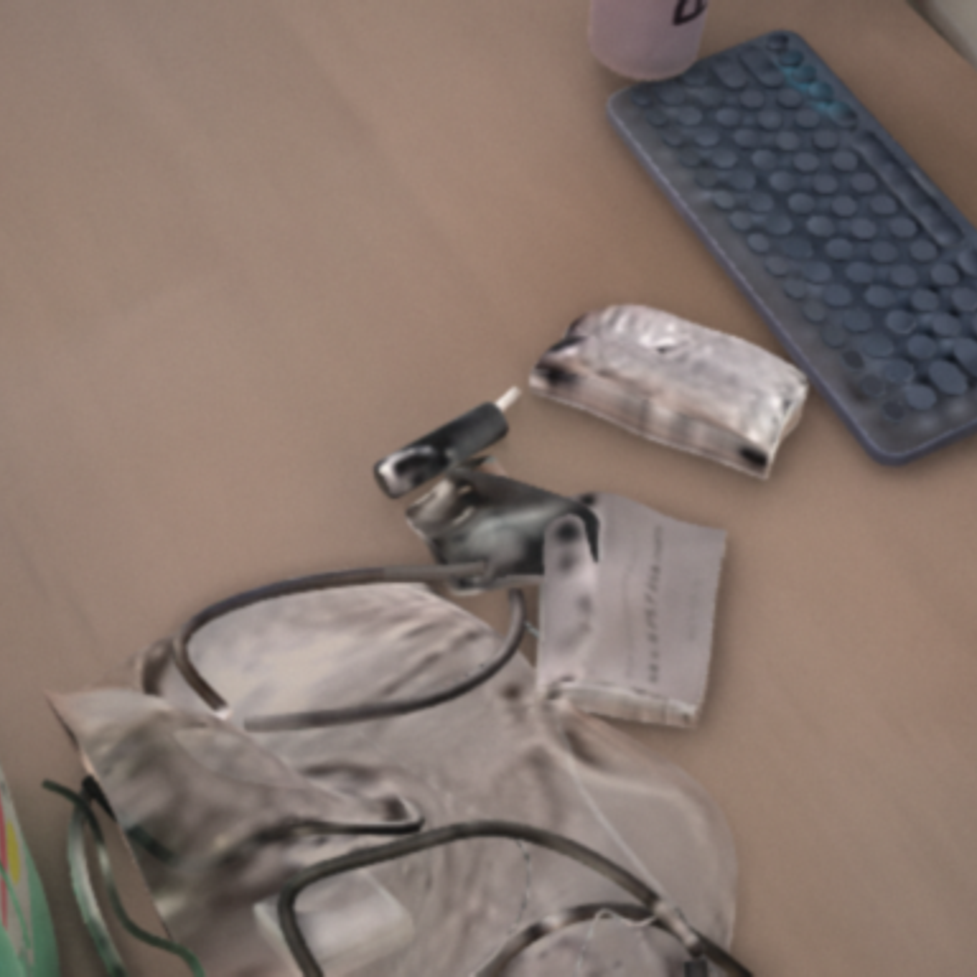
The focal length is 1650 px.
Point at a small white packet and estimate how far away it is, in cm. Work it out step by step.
Position in the image: (622, 629)
Edge pixels: (611, 716), (639, 504)
Span in pixels = sqrt((639 - 611)^2 + (716 - 504)^2) = 214 px
Real span: about 10.0 cm
Distance from the camera = focal length * real span / span in pixels = 1650 * 10.0 / 214 = 77.1 cm
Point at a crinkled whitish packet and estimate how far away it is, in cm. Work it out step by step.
Position in the image: (675, 400)
Edge pixels: (559, 341), (796, 424)
Span in pixels = sqrt((796 - 559)^2 + (424 - 341)^2) = 251 px
Real span: about 12.1 cm
Distance from the camera = focal length * real span / span in pixels = 1650 * 12.1 / 251 = 79.5 cm
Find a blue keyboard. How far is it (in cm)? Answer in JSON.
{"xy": [749, 118], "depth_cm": 91.1}
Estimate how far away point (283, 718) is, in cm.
67.5
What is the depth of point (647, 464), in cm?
78.9
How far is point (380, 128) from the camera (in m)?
0.912
